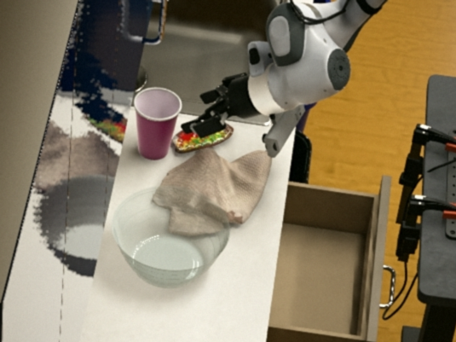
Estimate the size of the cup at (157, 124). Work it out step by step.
Physical size ≈ 13.5 cm
Edges: (157, 88), (157, 160)
Size in the image = 160 - 88 = 72 px
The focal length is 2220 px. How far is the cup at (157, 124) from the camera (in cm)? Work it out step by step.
Depth = focal length · physical size / size in the image = 2220 · 13.5 / 72 = 416.2 cm
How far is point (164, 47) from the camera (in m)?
4.541
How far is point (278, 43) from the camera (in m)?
3.855
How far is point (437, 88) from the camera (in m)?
4.402
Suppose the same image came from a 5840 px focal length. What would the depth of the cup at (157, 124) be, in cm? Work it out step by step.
Depth = focal length · physical size / size in the image = 5840 · 13.5 / 72 = 1095.0 cm
